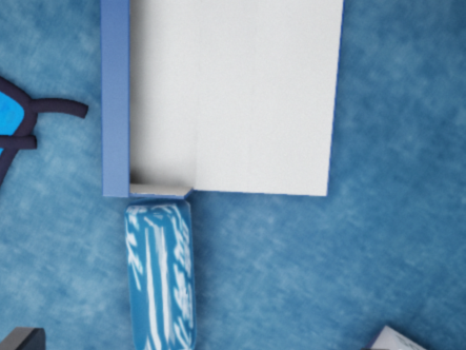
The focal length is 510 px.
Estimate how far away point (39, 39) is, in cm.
32.8
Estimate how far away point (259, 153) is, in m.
0.33
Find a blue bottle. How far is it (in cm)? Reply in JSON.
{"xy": [168, 276], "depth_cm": 31.1}
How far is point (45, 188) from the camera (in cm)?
34.9
